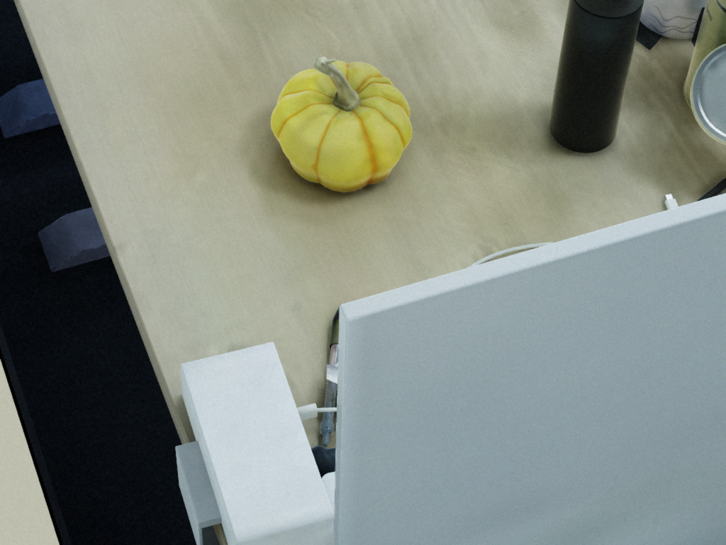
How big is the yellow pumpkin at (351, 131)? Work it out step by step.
Physical size ~ 12.6 cm
Opposite edges: (285, 85), (397, 162)
Size in pixels = sqrt((397 - 285)**2 + (162 - 85)**2) = 136 px
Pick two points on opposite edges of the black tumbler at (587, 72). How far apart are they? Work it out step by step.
Physical size ~ 6.3 cm
Opposite edges: (558, 67), (627, 79)
Size in pixels = sqrt((627 - 558)**2 + (79 - 67)**2) = 70 px
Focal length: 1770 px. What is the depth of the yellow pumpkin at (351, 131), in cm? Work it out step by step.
Depth = focal length * physical size / size in pixels = 1770 * 12.6 / 136 = 164.0 cm
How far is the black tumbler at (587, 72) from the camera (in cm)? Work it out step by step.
Depth = focal length * physical size / size in pixels = 1770 * 6.3 / 70 = 159.3 cm
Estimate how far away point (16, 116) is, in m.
2.715
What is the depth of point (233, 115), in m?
1.668
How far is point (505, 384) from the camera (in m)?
1.068
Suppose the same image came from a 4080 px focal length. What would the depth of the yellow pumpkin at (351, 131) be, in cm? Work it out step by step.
Depth = focal length * physical size / size in pixels = 4080 * 12.6 / 136 = 378.0 cm
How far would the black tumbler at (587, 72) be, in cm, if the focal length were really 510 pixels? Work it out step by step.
Depth = focal length * physical size / size in pixels = 510 * 6.3 / 70 = 45.9 cm
